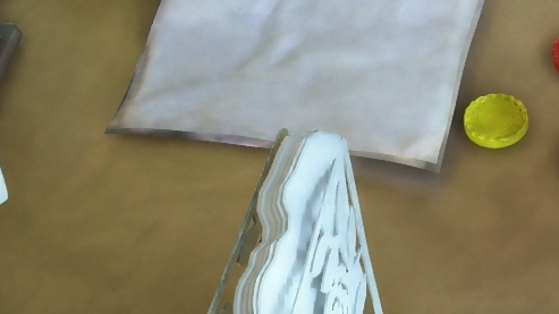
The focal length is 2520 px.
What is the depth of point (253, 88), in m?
1.256
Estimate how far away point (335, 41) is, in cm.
126.5
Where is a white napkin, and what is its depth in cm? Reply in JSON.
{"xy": [264, 11], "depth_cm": 128.4}
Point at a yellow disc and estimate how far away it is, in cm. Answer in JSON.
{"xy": [497, 130], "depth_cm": 122.1}
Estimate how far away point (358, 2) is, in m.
1.277
